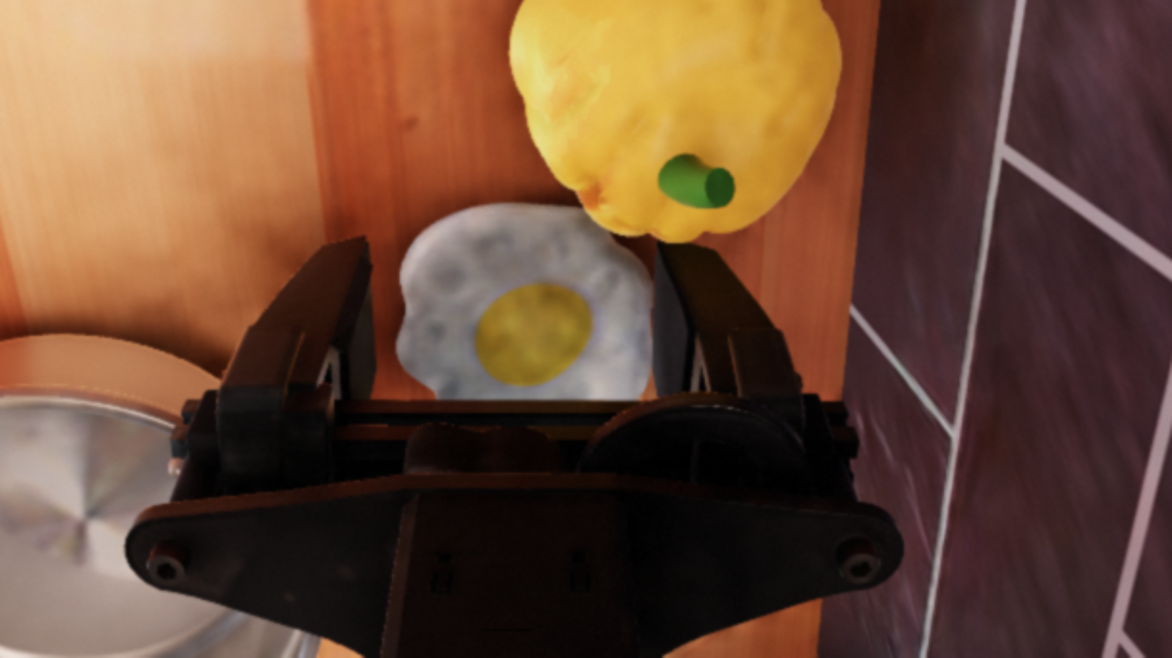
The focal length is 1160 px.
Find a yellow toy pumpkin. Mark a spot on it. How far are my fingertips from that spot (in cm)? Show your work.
Where the fingertips would meet: pixel (514, 303), depth ≈ 20.9 cm
Yellow toy pumpkin: pixel (699, 64), depth ≈ 17.5 cm
Forward = object depth - fingertip depth = 17.5 - 20.9 = -3.4 cm
Right of the fingertips ≈ 2.8 cm
Down from the fingertips ≈ -3.9 cm
Distance = √(forward² + right² + down²) = √((-3.4)² + 2.8² + (-3.9)²) = 5.9 cm
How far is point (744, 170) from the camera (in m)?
0.184
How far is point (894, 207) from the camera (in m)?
0.224
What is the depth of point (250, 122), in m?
0.211
